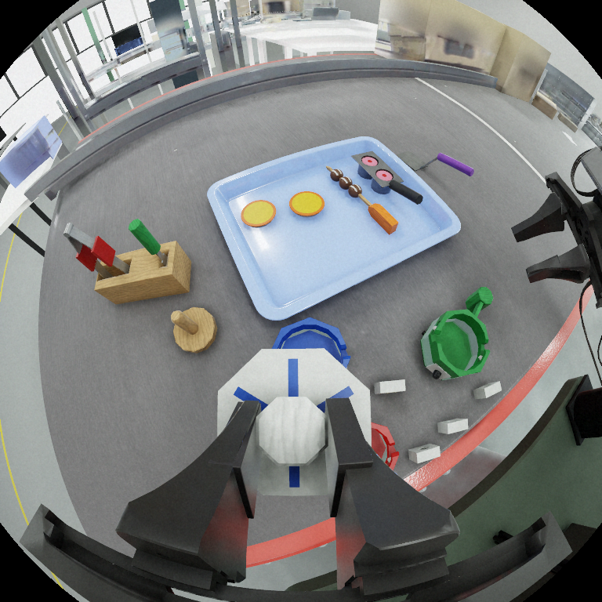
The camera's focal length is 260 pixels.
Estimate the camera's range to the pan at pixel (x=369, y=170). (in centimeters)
38.0 centimetres.
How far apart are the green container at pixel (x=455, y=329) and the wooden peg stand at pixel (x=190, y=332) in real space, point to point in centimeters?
33.7 centimetres.
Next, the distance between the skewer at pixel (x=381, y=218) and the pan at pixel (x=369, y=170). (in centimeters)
9.7 centimetres.
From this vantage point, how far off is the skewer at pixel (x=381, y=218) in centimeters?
35.6 centimetres.
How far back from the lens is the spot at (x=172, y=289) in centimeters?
32.2 centimetres.
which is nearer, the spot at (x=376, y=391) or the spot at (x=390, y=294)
The spot at (x=376, y=391).
